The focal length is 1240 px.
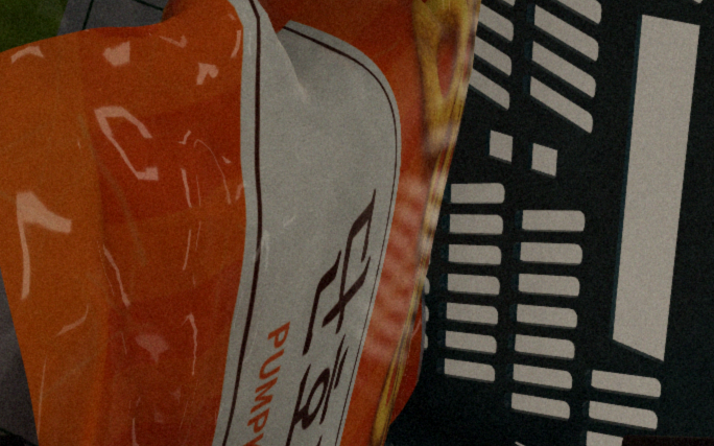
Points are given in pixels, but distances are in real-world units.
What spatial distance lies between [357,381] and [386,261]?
0.081 feet

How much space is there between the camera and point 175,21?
0.13m

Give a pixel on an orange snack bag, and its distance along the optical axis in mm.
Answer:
(328, 98), 161 mm

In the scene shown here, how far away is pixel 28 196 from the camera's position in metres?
0.12

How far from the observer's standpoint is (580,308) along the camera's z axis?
0.32 metres

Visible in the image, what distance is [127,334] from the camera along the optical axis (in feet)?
0.45

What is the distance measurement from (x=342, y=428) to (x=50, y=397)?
93mm

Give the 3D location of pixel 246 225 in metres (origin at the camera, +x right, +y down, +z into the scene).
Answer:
(-0.013, 0.000, 0.142)

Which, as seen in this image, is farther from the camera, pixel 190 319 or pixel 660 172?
pixel 660 172

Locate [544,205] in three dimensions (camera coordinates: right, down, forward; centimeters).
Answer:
(4.8, -0.5, 31.8)

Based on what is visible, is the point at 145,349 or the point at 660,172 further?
the point at 660,172

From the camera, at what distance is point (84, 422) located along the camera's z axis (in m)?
0.14

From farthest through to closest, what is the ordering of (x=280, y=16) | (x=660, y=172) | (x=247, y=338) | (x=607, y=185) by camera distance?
(x=660, y=172) → (x=607, y=185) → (x=280, y=16) → (x=247, y=338)

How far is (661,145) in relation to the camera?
1.600ft

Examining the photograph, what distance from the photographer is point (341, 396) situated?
0.20 meters

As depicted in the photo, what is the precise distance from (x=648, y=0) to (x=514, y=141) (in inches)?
2.23

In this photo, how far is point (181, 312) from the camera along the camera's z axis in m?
0.14

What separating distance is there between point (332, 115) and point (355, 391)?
0.219ft
